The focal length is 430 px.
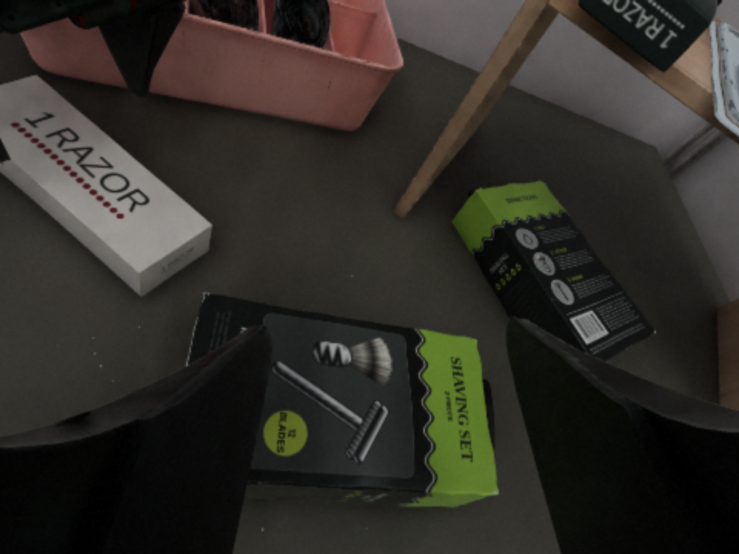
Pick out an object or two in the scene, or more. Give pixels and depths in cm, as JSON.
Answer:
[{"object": "white razor box", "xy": [45, 137], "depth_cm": 28.5}]

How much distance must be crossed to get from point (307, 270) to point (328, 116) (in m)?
0.172

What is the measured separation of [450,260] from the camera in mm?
409

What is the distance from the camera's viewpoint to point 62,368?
25.4cm

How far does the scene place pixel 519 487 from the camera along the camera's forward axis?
1.030ft

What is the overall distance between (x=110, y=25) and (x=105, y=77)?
11.8 centimetres

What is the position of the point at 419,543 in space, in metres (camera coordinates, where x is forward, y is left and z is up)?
(0.271, -0.031, -0.167)

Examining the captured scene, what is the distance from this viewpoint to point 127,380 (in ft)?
0.859

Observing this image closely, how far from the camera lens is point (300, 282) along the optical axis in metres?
0.339

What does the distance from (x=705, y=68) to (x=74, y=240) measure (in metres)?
0.414

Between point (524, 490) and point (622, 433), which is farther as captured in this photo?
point (524, 490)

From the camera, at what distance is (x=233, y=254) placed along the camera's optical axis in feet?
1.085

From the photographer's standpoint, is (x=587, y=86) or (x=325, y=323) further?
(x=587, y=86)

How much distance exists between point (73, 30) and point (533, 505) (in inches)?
18.99

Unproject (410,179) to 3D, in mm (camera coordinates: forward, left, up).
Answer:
(449, -43, 102)

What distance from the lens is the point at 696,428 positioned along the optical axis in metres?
0.063

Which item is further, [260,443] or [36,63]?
[36,63]

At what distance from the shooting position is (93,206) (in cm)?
27.3
